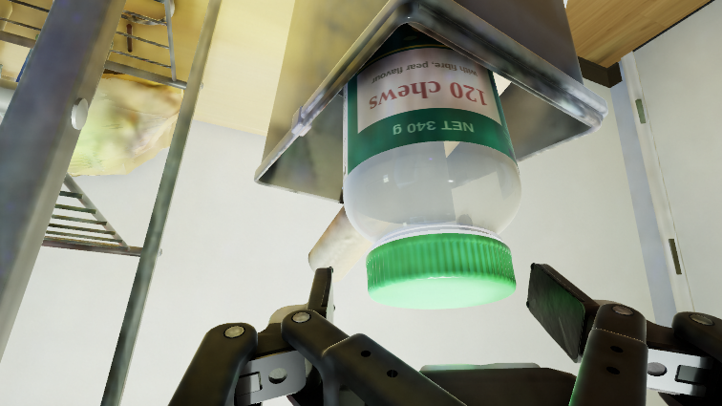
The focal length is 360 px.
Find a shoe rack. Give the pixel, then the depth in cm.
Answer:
[39,135], 10.1 cm

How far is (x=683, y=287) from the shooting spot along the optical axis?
1253 mm

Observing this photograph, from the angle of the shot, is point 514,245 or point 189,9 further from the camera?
point 514,245

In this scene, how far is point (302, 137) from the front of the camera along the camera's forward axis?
1.140 feet

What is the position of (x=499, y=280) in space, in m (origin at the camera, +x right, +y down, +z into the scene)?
(0.051, 0.028, 0.133)

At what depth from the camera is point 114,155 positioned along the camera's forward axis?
2.383 ft

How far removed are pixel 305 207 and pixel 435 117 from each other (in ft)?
2.736

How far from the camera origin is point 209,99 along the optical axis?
0.824 meters

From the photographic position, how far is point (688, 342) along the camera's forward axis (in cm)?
10.3

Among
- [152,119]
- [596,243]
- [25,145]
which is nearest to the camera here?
[25,145]

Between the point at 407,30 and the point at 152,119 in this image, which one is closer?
the point at 407,30

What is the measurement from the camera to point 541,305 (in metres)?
0.145

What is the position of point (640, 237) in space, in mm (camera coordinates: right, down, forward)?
(1097, 136, 1425)

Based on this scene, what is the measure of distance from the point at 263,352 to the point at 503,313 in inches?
44.48

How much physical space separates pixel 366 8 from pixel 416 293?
0.140m

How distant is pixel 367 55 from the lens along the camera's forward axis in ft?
0.530

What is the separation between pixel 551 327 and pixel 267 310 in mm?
800

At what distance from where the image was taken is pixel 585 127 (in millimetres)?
213
